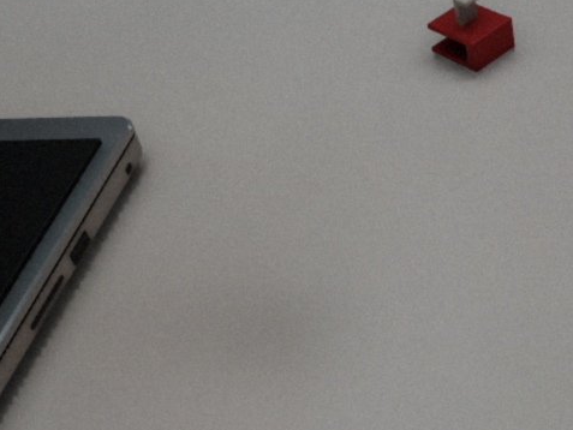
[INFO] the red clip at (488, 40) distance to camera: 396 millimeters.
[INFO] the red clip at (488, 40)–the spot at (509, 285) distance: 129 millimeters.
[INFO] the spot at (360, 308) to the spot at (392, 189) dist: 59 millimeters.
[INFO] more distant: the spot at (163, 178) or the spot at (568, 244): The spot at (163, 178).
